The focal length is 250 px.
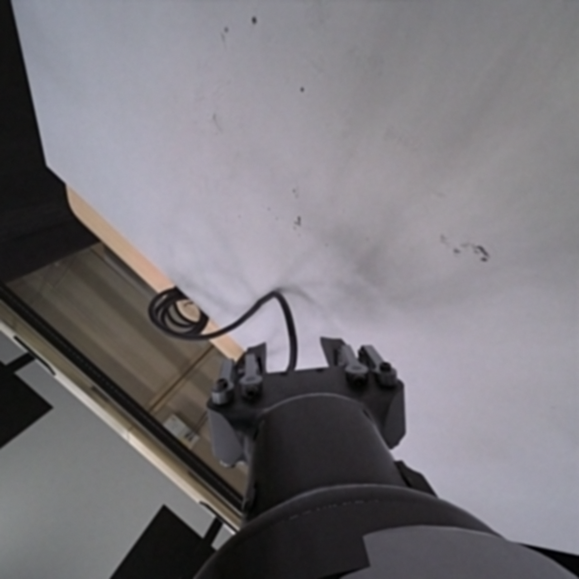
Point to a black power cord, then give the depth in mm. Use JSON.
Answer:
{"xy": [191, 338], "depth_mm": 297}

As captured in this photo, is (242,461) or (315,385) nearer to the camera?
(242,461)

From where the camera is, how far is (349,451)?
0.06 metres

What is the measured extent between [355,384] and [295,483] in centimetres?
6.6

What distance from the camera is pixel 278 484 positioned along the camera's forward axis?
0.06 meters

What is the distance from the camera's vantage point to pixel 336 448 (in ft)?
0.21

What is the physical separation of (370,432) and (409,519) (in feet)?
0.14

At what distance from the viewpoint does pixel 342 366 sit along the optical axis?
0.14m

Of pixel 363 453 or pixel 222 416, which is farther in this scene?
pixel 222 416

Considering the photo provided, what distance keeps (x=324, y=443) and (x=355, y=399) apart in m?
0.04

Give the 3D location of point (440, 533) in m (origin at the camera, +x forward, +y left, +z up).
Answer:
(0.033, -0.020, -0.032)

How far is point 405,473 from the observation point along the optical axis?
6.4cm

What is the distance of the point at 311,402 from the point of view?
8.4cm

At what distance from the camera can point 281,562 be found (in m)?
0.03

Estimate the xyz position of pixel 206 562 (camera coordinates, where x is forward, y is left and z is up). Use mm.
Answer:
(41, 14, -45)

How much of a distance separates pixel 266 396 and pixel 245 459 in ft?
0.08

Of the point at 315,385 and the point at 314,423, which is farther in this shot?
the point at 315,385

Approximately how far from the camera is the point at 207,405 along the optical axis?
11.1cm
